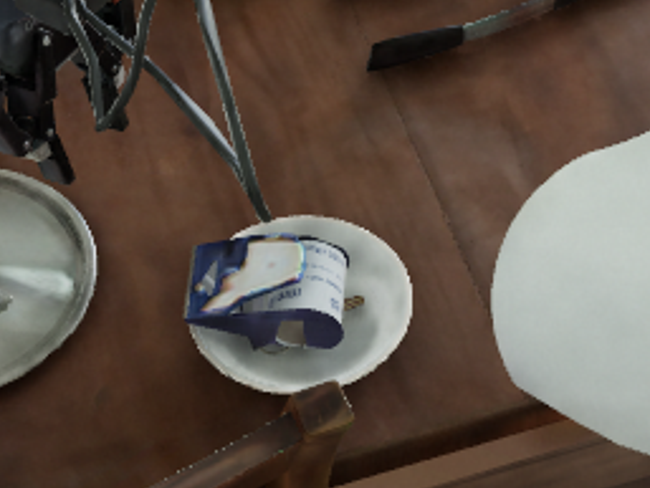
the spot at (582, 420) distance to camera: 697 millimetres
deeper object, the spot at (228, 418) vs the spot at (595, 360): the spot at (228, 418)
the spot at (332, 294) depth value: 1155 millimetres
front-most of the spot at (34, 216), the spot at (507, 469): the spot at (34, 216)
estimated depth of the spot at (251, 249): 1163 millimetres
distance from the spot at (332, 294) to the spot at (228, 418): 97 millimetres
